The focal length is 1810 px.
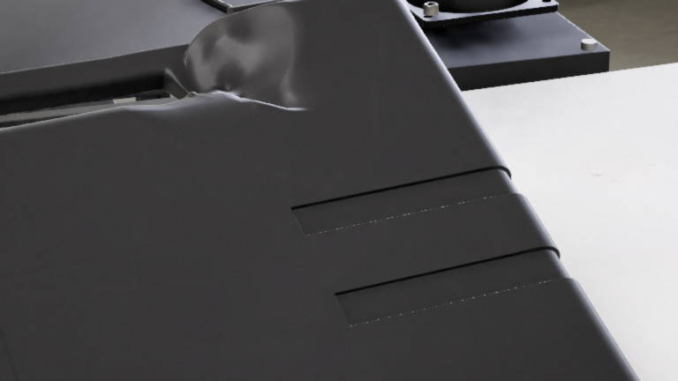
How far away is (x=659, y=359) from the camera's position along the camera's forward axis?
0.693 metres

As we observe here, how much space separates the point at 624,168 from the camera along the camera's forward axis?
86.4 cm

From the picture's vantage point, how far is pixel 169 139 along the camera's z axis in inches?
23.46

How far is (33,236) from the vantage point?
1.833ft

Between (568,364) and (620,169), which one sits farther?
(620,169)

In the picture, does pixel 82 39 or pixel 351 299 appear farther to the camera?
pixel 82 39

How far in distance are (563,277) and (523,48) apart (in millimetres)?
435

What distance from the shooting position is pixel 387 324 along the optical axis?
0.555 metres

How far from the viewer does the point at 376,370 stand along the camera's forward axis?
21.33 inches

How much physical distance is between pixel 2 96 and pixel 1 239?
0.276 feet

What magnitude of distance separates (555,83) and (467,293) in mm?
421

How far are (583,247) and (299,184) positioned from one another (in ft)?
0.757

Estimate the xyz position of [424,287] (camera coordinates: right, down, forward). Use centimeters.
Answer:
(2.7, 3.0, 56.9)

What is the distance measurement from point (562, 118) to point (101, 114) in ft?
1.246

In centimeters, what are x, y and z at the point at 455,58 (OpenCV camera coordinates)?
(6.3, -7.2, 98.8)

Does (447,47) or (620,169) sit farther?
(447,47)

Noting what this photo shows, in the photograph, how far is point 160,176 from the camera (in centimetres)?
58.4

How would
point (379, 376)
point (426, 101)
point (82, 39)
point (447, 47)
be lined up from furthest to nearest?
point (82, 39) > point (447, 47) > point (426, 101) > point (379, 376)

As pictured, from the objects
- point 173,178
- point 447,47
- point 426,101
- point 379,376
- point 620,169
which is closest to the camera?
point 379,376

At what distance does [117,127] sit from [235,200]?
49mm

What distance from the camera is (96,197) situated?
57.3 cm

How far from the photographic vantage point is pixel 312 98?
2.034 feet

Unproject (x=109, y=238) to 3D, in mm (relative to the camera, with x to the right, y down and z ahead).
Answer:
(-71, 15, 563)
